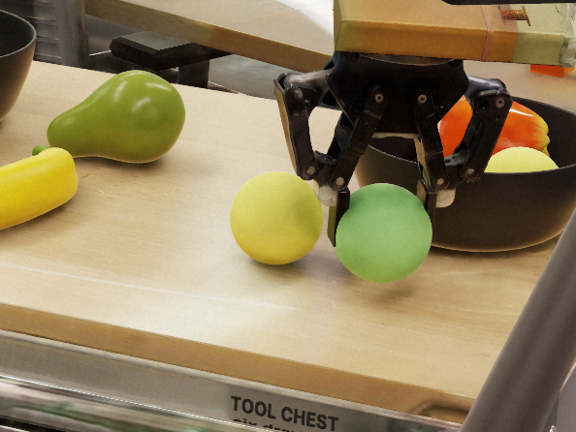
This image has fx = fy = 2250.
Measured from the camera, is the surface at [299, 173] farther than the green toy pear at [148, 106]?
no
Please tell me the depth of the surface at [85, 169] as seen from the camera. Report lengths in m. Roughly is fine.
1.6
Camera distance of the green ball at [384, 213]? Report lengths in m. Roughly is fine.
1.3
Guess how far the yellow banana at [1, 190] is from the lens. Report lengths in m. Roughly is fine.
1.4
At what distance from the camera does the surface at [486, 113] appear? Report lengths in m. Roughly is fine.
1.3
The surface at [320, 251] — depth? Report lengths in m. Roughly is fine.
1.4
